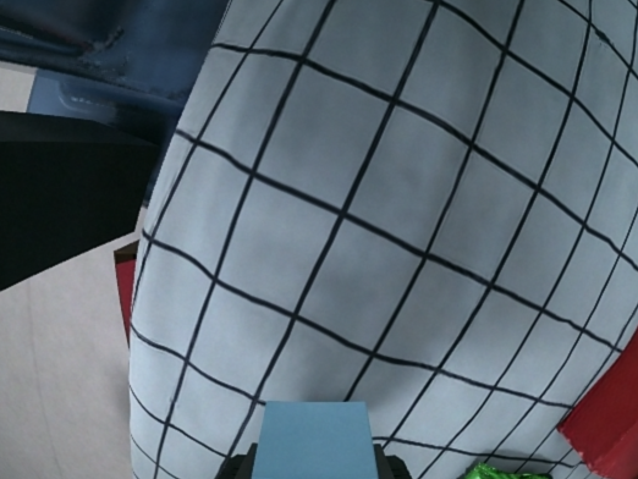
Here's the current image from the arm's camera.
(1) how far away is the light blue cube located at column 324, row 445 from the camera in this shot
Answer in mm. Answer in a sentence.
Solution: The distance from the camera to the light blue cube located at column 324, row 445 is 90 millimetres.
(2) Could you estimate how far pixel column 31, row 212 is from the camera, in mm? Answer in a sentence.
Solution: Relative to the camera, pixel column 31, row 212 sits at a depth of 230 millimetres.
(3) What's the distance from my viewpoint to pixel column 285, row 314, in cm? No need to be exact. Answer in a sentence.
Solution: The z-distance from the camera to pixel column 285, row 314 is 14 centimetres.
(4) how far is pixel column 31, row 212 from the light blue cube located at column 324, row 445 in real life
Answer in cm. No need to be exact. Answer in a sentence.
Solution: A string stretched from the light blue cube located at column 324, row 445 to pixel column 31, row 212 would measure 31 centimetres.
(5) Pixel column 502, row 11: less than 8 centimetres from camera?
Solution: No
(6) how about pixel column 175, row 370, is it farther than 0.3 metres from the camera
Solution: No
